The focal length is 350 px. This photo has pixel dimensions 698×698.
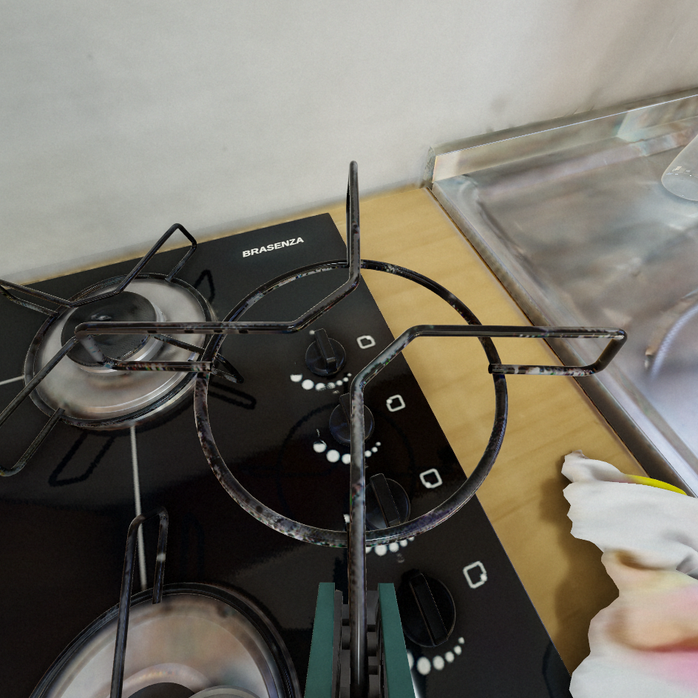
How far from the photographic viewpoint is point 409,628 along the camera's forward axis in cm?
19.1

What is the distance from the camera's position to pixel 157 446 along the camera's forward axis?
244 mm

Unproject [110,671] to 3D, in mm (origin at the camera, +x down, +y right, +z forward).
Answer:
(161, -119, 174)

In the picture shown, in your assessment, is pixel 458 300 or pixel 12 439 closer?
pixel 458 300

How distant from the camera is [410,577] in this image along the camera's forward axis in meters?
0.199

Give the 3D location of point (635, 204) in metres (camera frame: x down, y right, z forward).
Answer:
(-0.162, 0.319, 0.391)

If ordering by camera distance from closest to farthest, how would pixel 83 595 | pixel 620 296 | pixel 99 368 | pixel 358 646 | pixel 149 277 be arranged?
pixel 358 646 < pixel 83 595 < pixel 99 368 < pixel 149 277 < pixel 620 296

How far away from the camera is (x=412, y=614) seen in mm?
194

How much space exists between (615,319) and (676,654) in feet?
0.777

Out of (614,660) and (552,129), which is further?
(552,129)

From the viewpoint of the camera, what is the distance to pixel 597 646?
0.178 metres

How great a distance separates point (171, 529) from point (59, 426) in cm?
11.7

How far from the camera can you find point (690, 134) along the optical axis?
456 millimetres

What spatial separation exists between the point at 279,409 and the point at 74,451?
144mm

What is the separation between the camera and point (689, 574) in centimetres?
18.6

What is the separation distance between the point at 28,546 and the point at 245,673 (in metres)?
0.155

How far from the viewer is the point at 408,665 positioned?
0.076 meters
